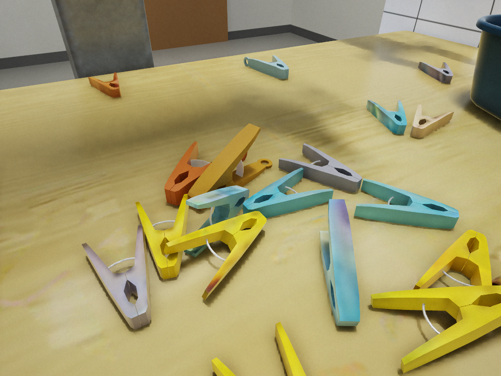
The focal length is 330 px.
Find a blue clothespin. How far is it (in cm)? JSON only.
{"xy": [338, 250], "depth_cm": 14.9}
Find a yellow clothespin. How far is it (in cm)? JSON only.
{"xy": [474, 266], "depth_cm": 15.7}
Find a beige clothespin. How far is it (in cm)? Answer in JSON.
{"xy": [428, 126], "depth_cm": 27.3}
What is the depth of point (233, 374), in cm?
11.7
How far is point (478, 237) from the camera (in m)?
0.171
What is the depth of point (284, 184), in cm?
21.0
